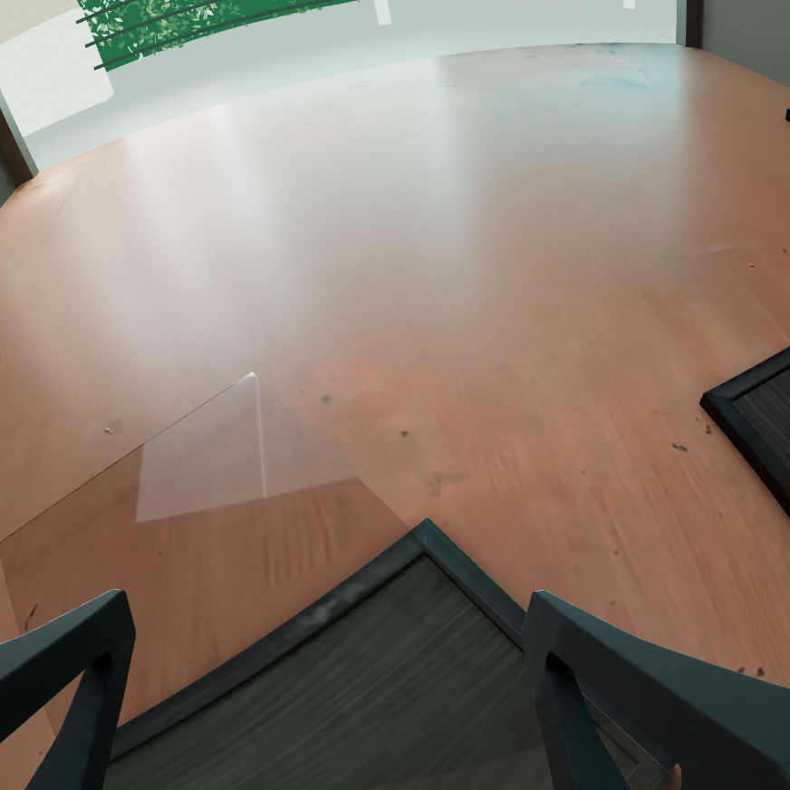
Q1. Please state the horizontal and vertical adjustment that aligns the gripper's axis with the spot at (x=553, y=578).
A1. right 0.162 m; down 0.154 m

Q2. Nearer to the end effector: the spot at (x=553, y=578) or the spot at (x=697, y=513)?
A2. spot at (x=553, y=578)

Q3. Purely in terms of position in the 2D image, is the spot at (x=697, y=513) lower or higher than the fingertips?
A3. higher

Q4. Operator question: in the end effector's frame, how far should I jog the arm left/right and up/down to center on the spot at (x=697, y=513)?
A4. right 0.292 m; down 0.117 m

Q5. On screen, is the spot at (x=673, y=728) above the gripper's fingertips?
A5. no

